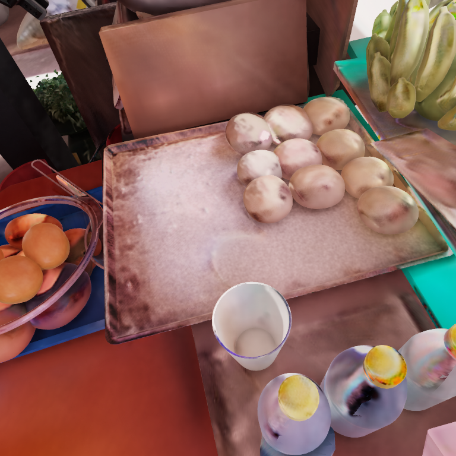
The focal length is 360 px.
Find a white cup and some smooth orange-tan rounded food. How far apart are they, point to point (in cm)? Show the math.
White cup: pixel (266, 326), depth: about 45.2 cm
Smooth orange-tan rounded food: pixel (41, 248), depth: about 54.6 cm
Gap in the image plane: about 34.3 cm
Depth gap = 54.6 - 45.2 = 9.4 cm
Distance = sqrt(gap in the image plane^2 + depth gap^2) = sqrt(34.3^2 + 9.4^2) = 35.6 cm
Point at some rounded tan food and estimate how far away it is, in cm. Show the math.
Position in the image: (319, 108)
Edges: (310, 119), (347, 107)
Size in the image = sqrt((347 - 310)^2 + (119 - 107)^2) = 39 px
Real size: about 6.7 cm
Depth = focal length * real size / size in the image = 360 * 6.7 / 39 = 61.8 cm
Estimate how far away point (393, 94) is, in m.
0.453
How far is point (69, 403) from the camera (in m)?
0.522
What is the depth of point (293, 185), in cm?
52.5
